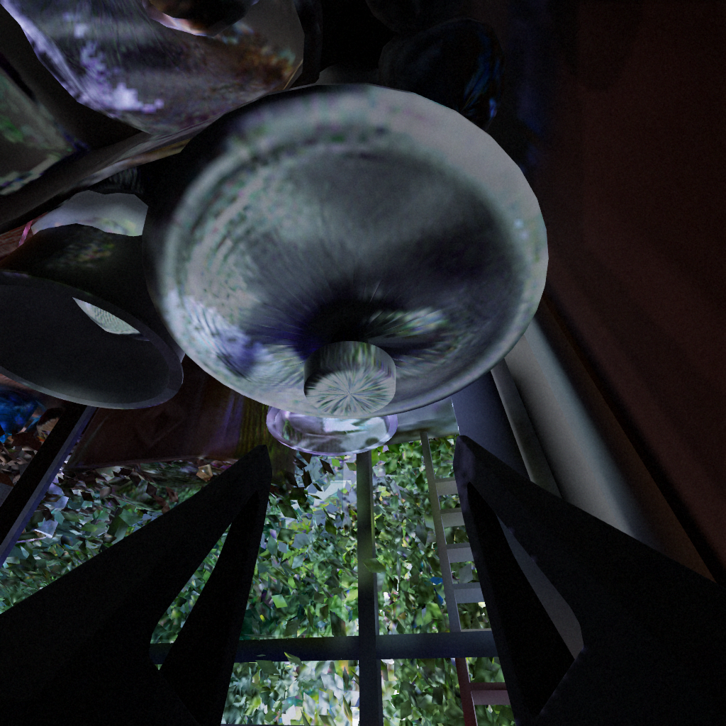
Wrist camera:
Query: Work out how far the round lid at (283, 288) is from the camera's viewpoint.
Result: 5.2 inches
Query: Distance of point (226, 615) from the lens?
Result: 3.2 inches
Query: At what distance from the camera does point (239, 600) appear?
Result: 3.4 inches
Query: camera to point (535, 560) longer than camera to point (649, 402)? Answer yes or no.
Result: no
